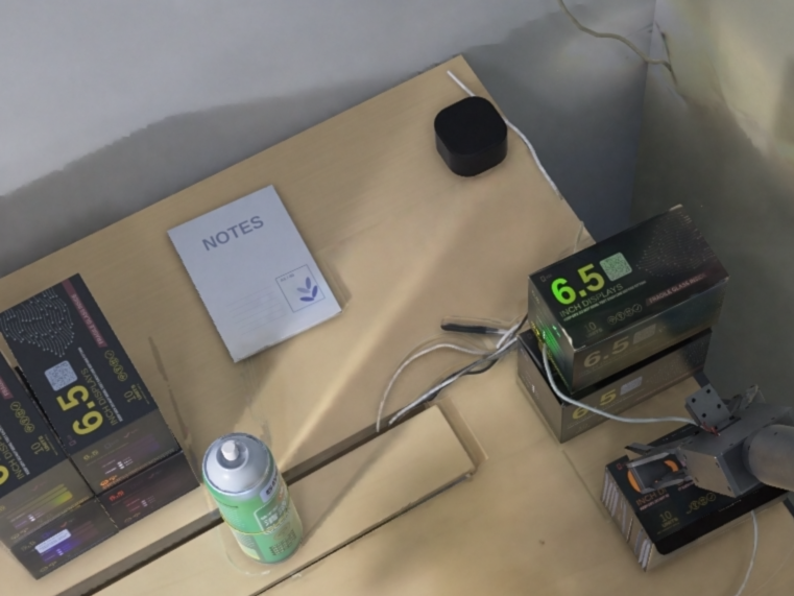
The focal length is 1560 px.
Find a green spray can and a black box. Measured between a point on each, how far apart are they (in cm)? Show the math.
Green spray can: at (268, 502), depth: about 145.6 cm
Black box: at (102, 433), depth: about 145.3 cm
Difference in the image plane: about 16.6 cm
Depth difference = 145.6 - 145.3 = 0.3 cm
Distance = sqrt(difference in the image plane^2 + depth difference^2) = sqrt(16.6^2 + 0.3^2) = 16.6 cm
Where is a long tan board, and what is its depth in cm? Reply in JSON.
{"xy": [407, 466], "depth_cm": 164.3}
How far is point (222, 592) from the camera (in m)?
1.592
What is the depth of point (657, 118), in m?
2.213
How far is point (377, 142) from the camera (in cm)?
182.1
